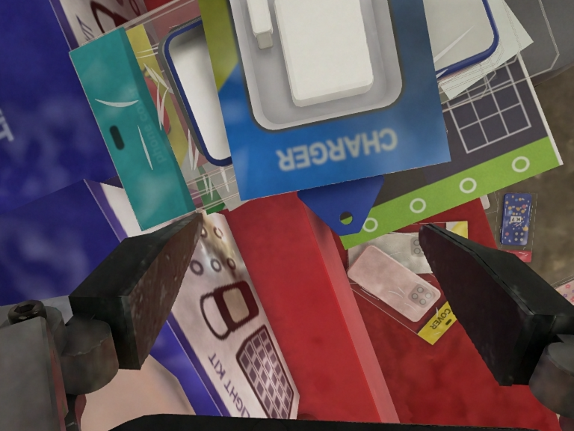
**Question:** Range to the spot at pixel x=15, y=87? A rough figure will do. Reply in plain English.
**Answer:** Measured from the camera, the spot at pixel x=15, y=87 is 0.23 metres away.

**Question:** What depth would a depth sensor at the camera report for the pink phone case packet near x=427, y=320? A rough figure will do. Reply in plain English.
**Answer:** The camera is separated from the pink phone case packet near x=427, y=320 by 0.63 metres.

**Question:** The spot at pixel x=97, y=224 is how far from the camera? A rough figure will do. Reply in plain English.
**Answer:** The z-distance from the camera to the spot at pixel x=97, y=224 is 0.21 metres.

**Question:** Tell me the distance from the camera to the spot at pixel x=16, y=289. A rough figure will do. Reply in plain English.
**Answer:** Relative to the camera, the spot at pixel x=16, y=289 sits at a depth of 0.23 metres.

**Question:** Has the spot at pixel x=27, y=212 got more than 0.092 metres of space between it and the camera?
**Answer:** yes

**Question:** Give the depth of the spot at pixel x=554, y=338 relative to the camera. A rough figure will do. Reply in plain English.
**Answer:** The distance between the lens and the spot at pixel x=554, y=338 is 0.07 metres.

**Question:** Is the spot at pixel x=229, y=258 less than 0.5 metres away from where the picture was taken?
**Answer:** yes

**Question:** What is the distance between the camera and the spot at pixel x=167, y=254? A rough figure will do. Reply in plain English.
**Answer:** The scene depth at the spot at pixel x=167, y=254 is 0.09 metres.

